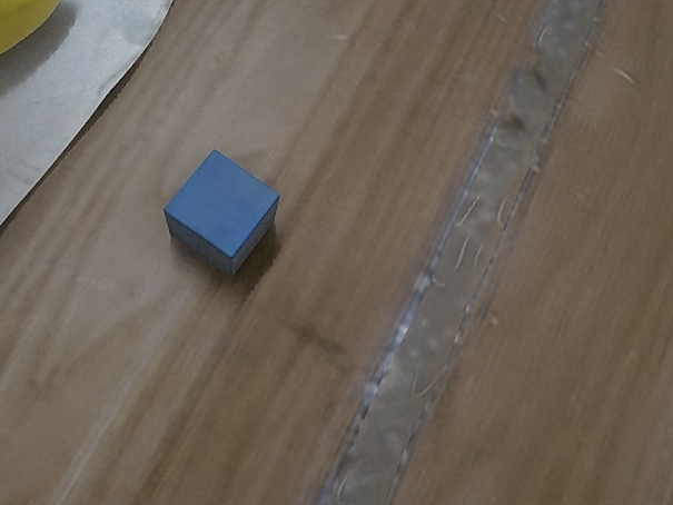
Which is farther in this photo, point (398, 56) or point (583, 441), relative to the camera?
point (398, 56)

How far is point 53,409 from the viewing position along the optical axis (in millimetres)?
191

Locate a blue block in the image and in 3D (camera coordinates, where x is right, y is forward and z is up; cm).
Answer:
(229,205), at (-3.3, 19.1, 1.4)

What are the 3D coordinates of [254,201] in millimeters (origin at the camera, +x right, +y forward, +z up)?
(-25, 193, 16)

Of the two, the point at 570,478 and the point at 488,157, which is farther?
the point at 488,157

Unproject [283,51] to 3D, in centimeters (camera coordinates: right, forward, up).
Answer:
(-2.0, 23.8, 7.6)

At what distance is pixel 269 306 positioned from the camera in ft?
0.691

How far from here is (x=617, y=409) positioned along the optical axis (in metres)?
0.222

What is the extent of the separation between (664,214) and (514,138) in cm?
6.5

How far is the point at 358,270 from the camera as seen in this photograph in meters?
0.219

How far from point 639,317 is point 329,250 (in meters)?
0.116

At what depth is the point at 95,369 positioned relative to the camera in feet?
0.642

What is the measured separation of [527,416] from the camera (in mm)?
216

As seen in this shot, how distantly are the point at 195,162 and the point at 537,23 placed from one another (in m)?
0.153

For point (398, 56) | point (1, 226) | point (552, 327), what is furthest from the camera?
point (398, 56)

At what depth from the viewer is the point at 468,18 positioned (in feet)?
0.842

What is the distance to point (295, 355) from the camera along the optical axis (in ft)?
0.681

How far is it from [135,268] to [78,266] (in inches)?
0.71
